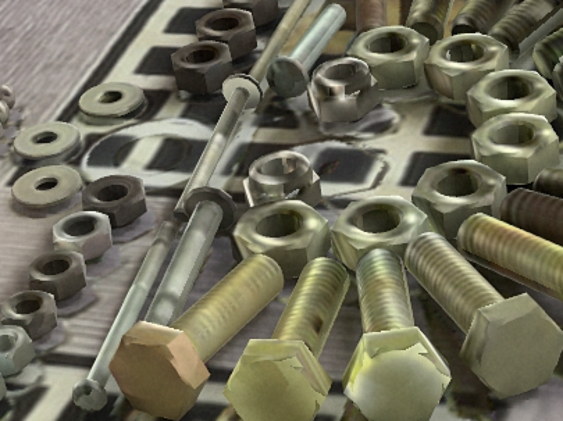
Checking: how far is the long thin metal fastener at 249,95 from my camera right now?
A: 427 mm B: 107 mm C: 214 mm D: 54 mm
A

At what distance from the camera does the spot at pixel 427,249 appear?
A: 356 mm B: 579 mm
A

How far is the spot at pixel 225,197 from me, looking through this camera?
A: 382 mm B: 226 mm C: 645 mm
A

